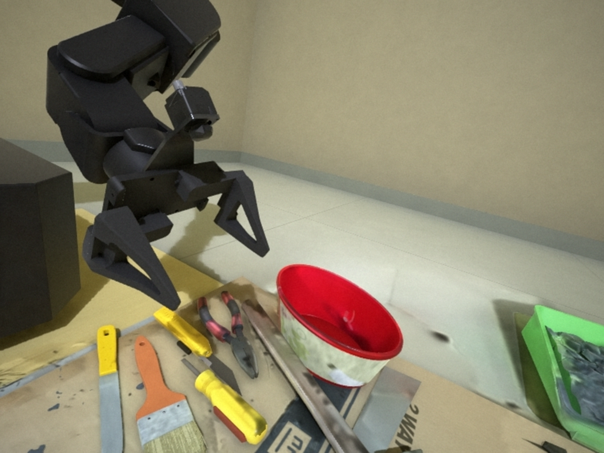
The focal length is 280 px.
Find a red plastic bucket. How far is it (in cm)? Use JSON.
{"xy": [329, 328], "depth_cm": 55.5}
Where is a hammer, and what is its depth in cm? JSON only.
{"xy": [340, 435], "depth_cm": 32.9}
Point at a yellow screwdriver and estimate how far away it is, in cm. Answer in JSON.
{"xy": [230, 406], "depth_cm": 34.5}
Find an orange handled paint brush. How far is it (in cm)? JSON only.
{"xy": [160, 429], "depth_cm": 32.0}
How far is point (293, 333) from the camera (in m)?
0.45
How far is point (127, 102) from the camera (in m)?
0.27
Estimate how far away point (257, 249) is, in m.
0.29
